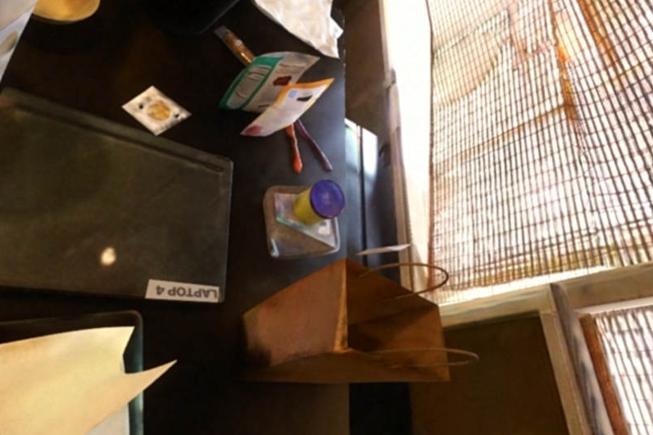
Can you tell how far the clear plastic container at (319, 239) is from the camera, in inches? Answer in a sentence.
The camera is 32.5 inches from the clear plastic container at (319, 239).
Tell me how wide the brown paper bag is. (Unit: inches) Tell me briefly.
13.5 inches or so.
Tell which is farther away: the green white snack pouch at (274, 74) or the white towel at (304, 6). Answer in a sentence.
The white towel lies farther out.
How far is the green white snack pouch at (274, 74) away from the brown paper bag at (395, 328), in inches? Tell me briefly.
Roughly 21.8 inches in a straight line.
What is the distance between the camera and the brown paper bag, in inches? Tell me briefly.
Close to 28.1 inches.
